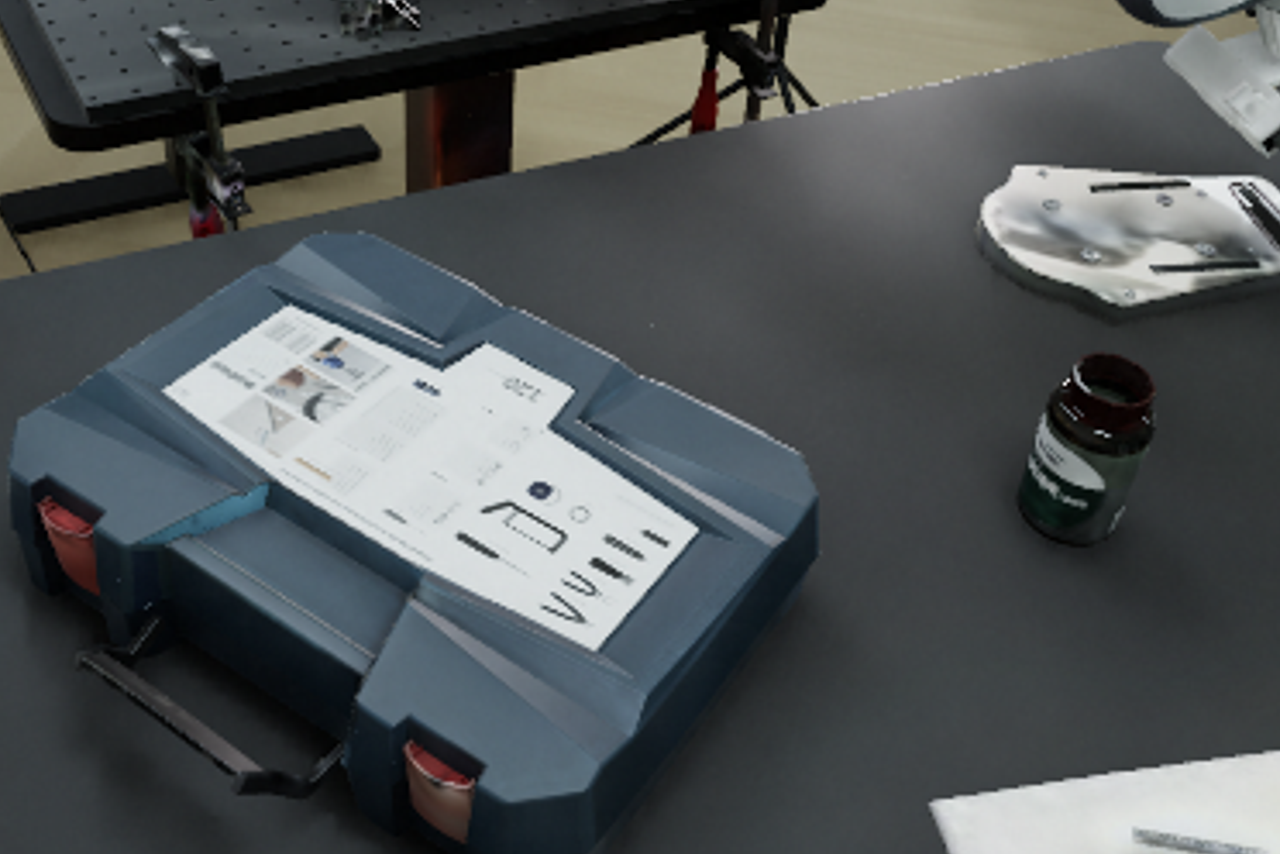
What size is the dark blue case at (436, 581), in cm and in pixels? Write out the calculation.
Real span ≈ 38.6 cm
Endpoints: (65, 393), (708, 719)
Apparent span = √((708 - 65)² + (719 - 393)²) = 721 px
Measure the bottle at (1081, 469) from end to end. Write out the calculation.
Real span ≈ 12.1 cm
Endpoints: (1056, 543), (1121, 358)
Apparent span = √((1121 - 1056)² + (543 - 358)²) = 196 px
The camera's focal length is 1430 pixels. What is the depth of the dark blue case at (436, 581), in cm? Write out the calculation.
Depth = focal length × real span / apparent span = 1430 × 38.6 / 721 = 76.6 cm
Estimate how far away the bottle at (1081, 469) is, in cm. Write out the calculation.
Depth = focal length × real span / apparent span = 1430 × 12.1 / 196 = 88.3 cm
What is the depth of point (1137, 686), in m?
0.803
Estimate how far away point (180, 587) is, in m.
0.713
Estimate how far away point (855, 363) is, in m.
1.002
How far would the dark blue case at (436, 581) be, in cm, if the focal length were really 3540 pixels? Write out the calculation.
Depth = focal length × real span / apparent span = 3540 × 38.6 / 721 = 189.5 cm
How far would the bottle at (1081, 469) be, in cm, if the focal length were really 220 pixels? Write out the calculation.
Depth = focal length × real span / apparent span = 220 × 12.1 / 196 = 13.6 cm
